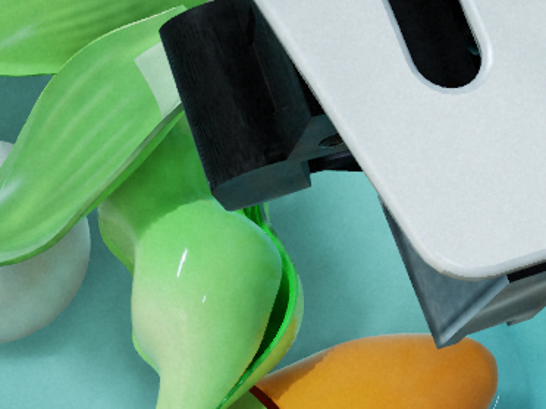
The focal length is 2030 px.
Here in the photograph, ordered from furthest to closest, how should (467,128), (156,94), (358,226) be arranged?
(358,226), (156,94), (467,128)

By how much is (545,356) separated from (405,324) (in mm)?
29

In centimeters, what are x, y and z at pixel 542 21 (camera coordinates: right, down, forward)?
(2.4, -1.6, 17.7)

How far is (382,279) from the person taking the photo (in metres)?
0.39

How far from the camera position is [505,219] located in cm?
17.1

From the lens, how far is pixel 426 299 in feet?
0.63

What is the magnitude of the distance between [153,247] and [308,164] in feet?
0.29

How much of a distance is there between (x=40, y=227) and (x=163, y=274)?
0.092 ft

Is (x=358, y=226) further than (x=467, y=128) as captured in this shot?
Yes

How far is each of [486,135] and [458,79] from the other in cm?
1.8

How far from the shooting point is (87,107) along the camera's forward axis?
359 millimetres

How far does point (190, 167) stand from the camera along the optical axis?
35.1cm

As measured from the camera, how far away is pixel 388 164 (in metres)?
0.17

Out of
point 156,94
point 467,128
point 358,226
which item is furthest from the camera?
point 358,226

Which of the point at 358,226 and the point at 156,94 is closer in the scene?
the point at 156,94

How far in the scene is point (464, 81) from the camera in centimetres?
18.9

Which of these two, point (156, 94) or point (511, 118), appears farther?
point (156, 94)

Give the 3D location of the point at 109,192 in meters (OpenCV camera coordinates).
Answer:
(-0.027, -0.002, 0.339)

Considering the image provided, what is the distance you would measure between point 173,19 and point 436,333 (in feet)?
0.16

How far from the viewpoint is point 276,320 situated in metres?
0.36

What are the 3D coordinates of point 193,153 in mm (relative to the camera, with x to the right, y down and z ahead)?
(-14, -9, 353)

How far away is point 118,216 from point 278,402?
4.2 centimetres

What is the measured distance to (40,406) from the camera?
37.8 centimetres
